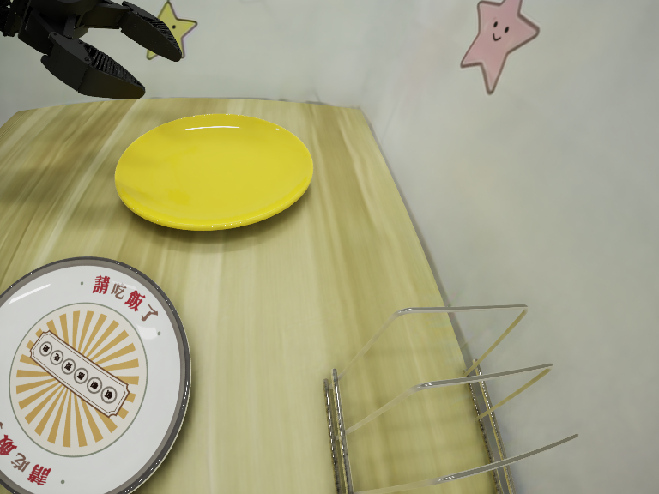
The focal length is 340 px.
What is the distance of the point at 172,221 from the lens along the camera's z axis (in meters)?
0.251

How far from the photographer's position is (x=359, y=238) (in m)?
0.305

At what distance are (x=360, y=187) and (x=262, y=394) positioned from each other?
23.8 centimetres

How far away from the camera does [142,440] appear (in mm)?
149

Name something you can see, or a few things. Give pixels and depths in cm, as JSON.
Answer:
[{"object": "yellow plate", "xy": [250, 153], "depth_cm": 35.6}, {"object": "wire plate rack", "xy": [341, 439], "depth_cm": 16.5}]

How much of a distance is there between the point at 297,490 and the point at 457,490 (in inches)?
3.99

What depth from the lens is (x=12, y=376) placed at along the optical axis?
0.484 ft

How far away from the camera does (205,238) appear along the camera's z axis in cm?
27.1

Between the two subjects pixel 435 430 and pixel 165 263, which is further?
pixel 165 263

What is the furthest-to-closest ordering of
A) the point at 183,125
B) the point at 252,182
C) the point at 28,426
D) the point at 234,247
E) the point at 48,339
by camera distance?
the point at 183,125 → the point at 252,182 → the point at 234,247 → the point at 48,339 → the point at 28,426

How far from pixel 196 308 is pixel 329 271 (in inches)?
4.27

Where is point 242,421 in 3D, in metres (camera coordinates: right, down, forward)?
(-0.052, 0.104, 0.180)

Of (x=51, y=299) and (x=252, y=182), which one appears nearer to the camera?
(x=51, y=299)

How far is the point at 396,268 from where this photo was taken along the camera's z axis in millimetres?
288

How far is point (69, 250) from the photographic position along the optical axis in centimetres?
23.2

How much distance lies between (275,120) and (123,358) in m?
0.352

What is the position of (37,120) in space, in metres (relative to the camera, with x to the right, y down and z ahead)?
(-0.449, -0.194, 0.360)

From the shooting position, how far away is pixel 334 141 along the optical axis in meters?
0.418
